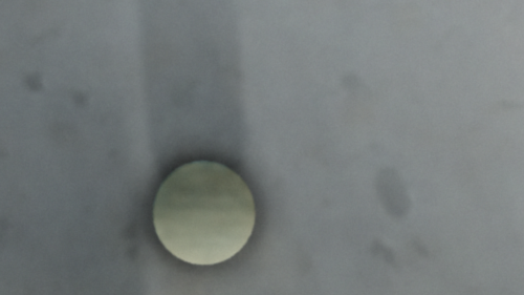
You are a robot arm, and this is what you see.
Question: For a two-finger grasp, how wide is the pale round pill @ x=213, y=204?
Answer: 0.011 meters

